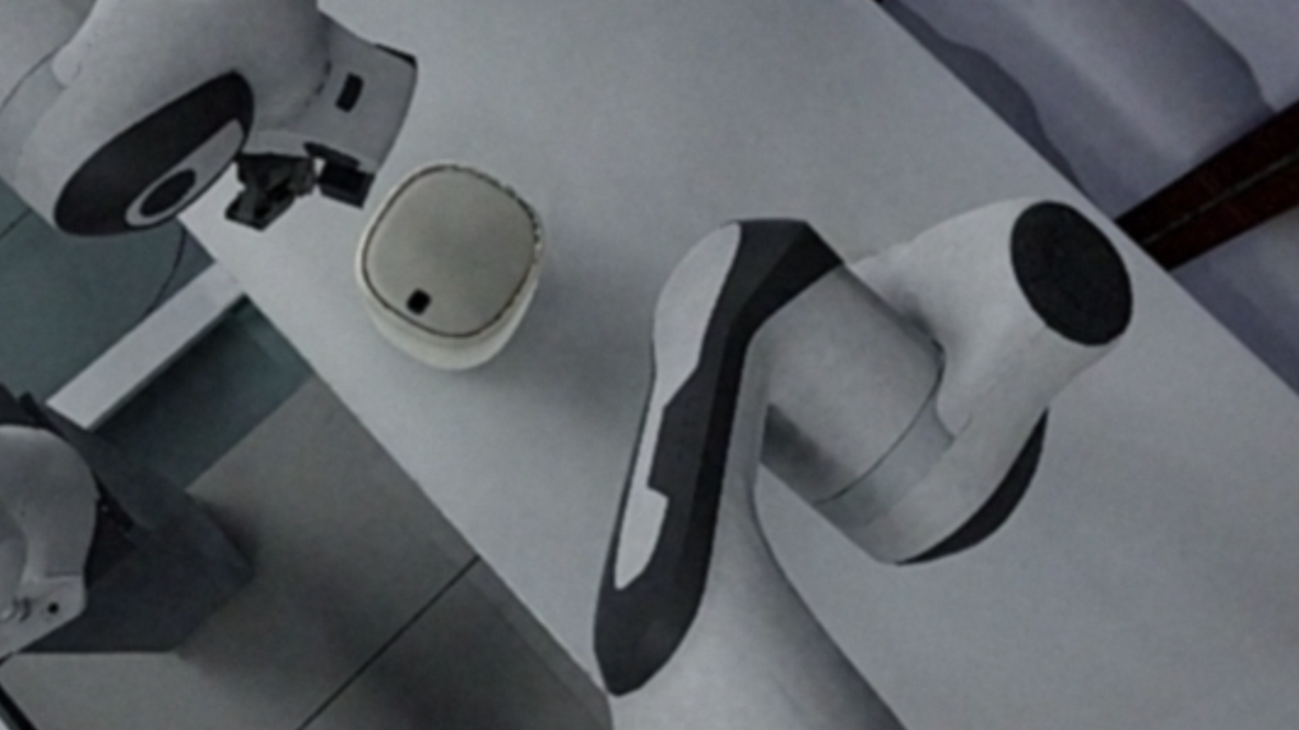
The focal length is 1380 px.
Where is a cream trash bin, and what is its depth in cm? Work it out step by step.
Pixel: (457, 279)
Edges: (404, 351), (492, 176)
Span in the image = sqrt((492 - 404)^2 + (351 - 176)^2) = 196 px
Actual span ≈ 15.4 cm
Distance = focal length * actual span / span in the image = 1380 * 15.4 / 196 = 108.4 cm
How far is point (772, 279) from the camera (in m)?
0.60
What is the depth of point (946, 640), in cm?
110.1
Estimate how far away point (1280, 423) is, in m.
1.18
